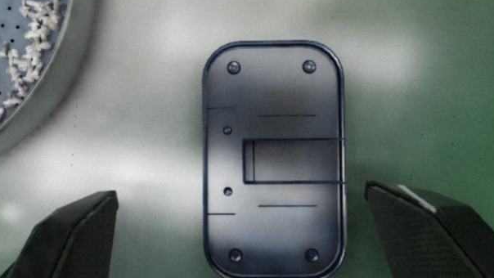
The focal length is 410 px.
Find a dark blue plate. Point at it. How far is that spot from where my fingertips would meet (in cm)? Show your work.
Where the fingertips would meet: at (242, 196), depth ~ 10.9 cm
Dark blue plate: at (253, 228), depth ~ 12.0 cm
Ahead = object depth - fingertip depth = 12.0 - 10.9 = 1.1 cm
Right of the fingertips ~ 0.4 cm
Down from the fingertips ~ 1.1 cm
Straight-line distance = sqrt(ahead**2 + right**2 + down**2) = sqrt(1.1**2 + 0.4**2 + 1.1**2) = 1.6 cm
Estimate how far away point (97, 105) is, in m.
0.124
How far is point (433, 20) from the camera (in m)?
0.122
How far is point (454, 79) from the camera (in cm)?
12.1
